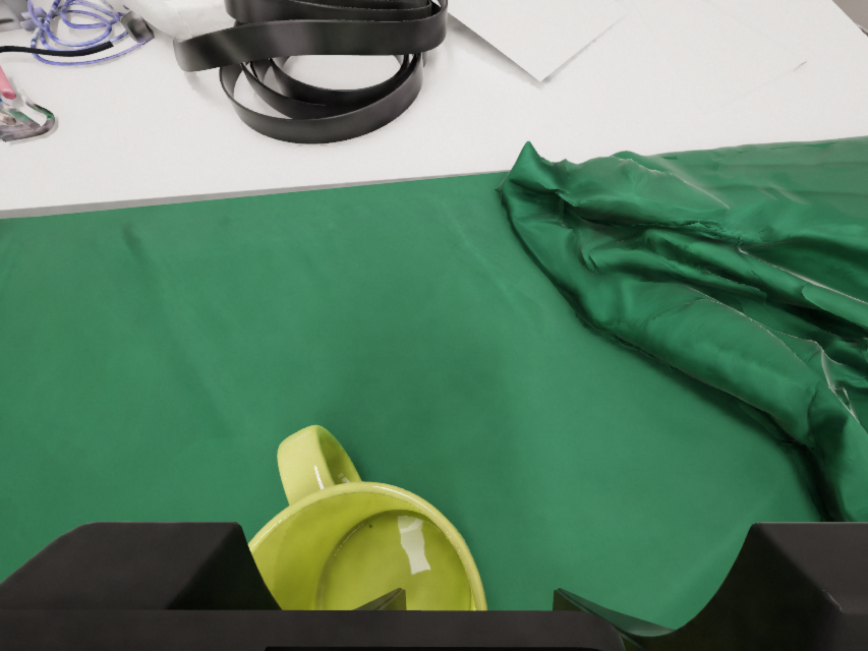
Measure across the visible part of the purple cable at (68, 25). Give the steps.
Real size ≈ 10.3 cm
Edges: (20, 25), (110, 25)
Size in the image = 110 − 20 = 90 px
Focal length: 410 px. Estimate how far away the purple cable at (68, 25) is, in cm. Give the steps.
Depth = focal length × real size ÷ size in the image = 410 × 10.3 ÷ 90 = 46.9 cm
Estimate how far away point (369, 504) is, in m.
0.177
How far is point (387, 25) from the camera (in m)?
0.361
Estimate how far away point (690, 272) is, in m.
0.277
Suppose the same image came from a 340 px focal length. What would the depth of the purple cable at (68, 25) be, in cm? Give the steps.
Depth = focal length × real size ÷ size in the image = 340 × 10.3 ÷ 90 = 38.9 cm
